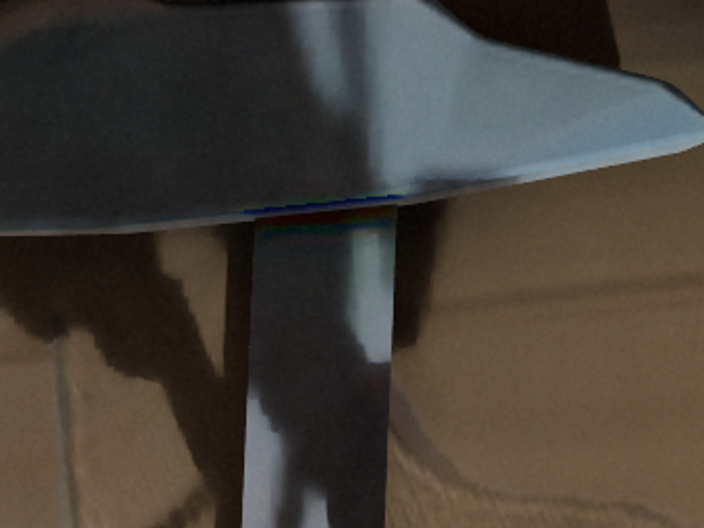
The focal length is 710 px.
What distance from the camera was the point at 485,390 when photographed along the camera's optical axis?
0.602ft

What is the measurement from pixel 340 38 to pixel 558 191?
0.073 meters

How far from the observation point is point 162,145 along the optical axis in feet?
0.463

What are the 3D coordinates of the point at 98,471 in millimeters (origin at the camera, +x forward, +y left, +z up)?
(188, 67, -55)

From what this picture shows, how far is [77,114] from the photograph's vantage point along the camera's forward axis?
0.466ft

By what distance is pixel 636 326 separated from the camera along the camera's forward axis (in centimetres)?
18.2

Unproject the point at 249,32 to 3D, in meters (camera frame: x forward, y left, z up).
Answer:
(0.141, 0.019, 0.044)

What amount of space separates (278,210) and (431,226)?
0.176ft

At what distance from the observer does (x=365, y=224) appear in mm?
151

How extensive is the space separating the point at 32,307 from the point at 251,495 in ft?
0.262

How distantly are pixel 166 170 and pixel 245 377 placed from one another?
0.216 ft

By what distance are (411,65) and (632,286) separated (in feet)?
0.283

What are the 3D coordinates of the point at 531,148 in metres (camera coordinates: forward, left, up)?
(0.138, -0.035, 0.022)

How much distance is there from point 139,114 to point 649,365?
5.38 inches

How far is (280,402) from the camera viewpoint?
152 millimetres

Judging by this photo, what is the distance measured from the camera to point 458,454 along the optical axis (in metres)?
0.185

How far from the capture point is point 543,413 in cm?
18.3

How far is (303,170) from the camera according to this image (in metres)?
0.140
